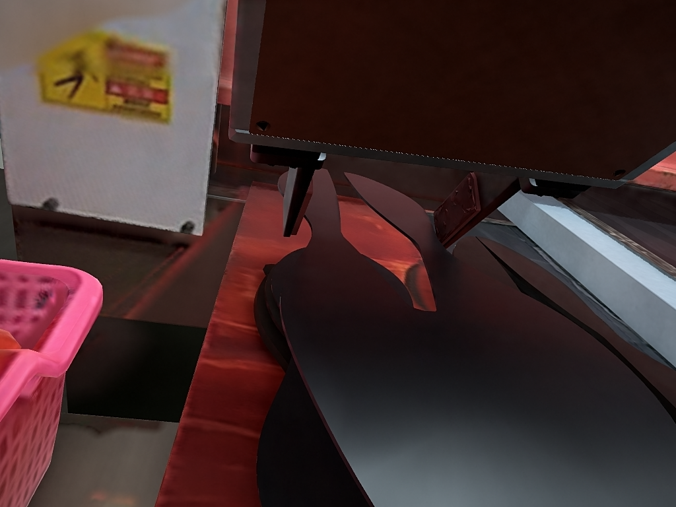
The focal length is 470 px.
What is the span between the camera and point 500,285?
20.4cm

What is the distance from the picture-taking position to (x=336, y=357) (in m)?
0.13

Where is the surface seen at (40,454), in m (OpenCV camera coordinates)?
(-0.226, 0.152, 0.358)

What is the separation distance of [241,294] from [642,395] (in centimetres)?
24.5

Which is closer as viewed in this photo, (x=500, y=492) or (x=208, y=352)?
(x=500, y=492)

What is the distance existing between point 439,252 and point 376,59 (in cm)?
12.2

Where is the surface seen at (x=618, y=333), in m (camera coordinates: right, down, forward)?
(0.225, 0.064, 0.378)

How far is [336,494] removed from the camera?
0.17 meters

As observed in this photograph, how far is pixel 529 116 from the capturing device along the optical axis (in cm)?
14.5

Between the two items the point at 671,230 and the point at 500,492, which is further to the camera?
the point at 671,230

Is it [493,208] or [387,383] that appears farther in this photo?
[493,208]

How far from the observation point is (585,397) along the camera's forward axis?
140 mm

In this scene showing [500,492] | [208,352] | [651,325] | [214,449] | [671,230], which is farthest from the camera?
[671,230]

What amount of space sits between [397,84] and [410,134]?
2.3 centimetres

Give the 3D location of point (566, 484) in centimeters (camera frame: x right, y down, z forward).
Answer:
(5.5, 5.6, 11.4)

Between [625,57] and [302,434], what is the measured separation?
17.0 cm

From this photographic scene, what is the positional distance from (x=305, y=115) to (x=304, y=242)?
286 millimetres

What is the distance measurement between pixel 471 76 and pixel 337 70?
37mm

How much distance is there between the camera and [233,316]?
0.998 ft

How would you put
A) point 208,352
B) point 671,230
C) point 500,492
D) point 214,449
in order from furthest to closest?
point 671,230 > point 208,352 > point 214,449 > point 500,492

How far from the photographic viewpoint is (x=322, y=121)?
0.14 m

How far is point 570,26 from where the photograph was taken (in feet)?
0.38

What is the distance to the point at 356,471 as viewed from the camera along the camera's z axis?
106 mm
